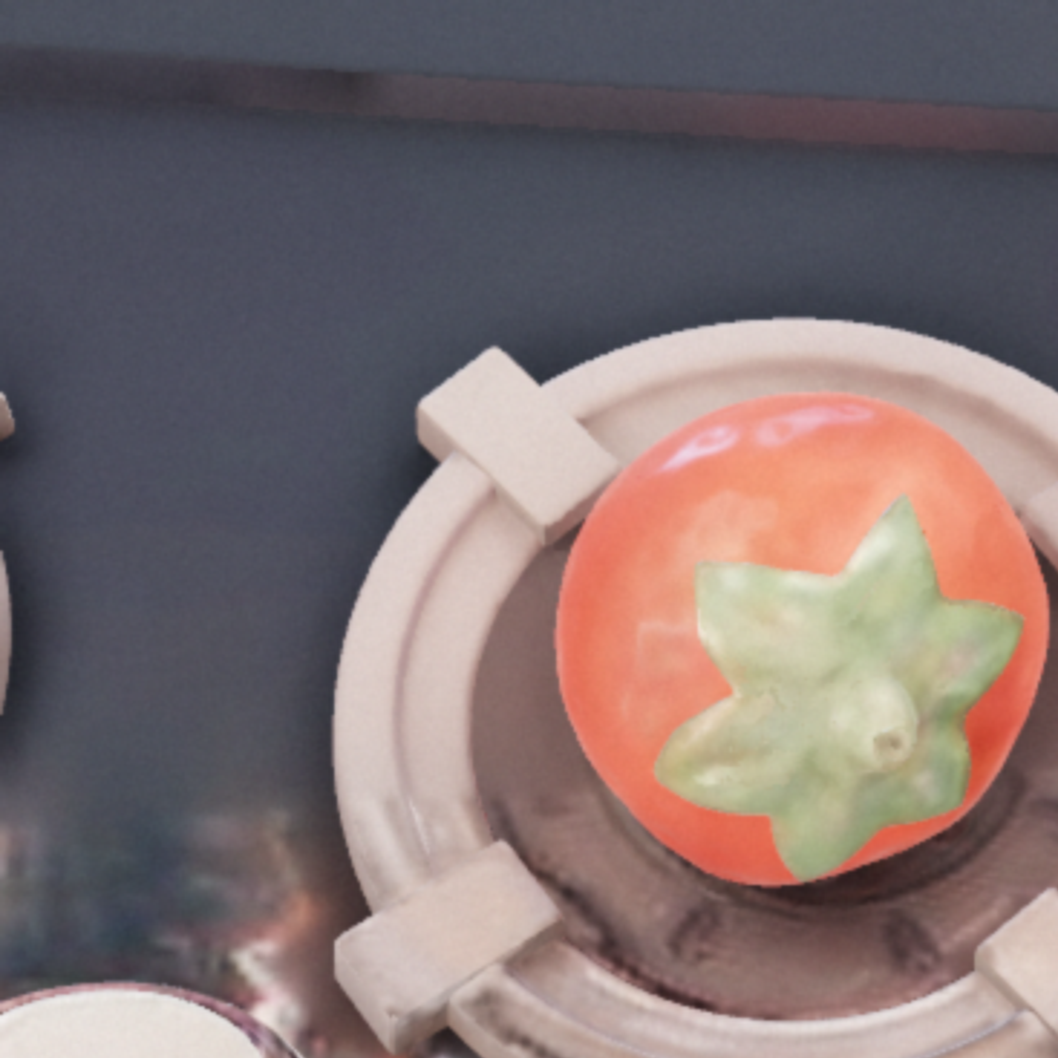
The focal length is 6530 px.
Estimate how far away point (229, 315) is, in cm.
59.3
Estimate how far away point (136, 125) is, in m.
0.602
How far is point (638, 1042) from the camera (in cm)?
55.4
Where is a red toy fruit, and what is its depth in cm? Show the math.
Pixel: (753, 699)
Opposite edges: (582, 743), (1020, 524)
Size in the image = sqrt((1020 - 582)^2 + (743 - 524)^2) = 490 px
Actual size: about 4.1 cm
Distance = focal length * actual size / size in the image = 6530 * 4.1 / 490 = 54.6 cm
